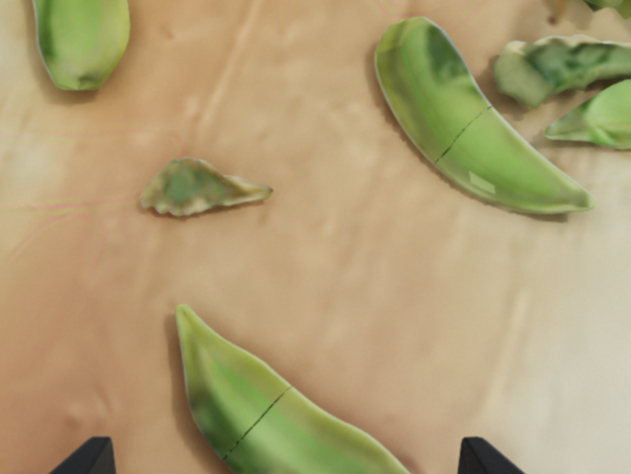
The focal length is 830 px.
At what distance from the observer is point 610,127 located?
17.6 centimetres

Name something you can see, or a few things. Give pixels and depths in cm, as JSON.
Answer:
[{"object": "green plant scrap", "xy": [516, 66], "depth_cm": 17.8}, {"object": "green pod", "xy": [282, 460], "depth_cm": 14.2}]

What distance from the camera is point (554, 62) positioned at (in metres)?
0.178

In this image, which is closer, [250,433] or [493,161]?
[250,433]

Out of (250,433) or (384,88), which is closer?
(250,433)

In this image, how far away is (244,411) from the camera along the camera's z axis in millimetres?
145

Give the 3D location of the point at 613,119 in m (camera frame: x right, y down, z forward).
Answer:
(0.062, -0.024, 0.174)

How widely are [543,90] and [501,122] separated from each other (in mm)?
15

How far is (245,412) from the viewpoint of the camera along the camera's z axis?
0.475ft

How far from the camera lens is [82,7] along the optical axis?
0.579 ft

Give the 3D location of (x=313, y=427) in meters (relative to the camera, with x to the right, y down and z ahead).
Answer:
(0.000, 0.033, 0.145)

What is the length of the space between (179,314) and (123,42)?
6.2 centimetres

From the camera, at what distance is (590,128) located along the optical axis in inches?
6.92

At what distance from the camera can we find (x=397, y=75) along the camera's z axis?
0.177m

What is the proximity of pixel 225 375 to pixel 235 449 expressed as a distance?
0.014 m

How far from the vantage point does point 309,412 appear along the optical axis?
146mm
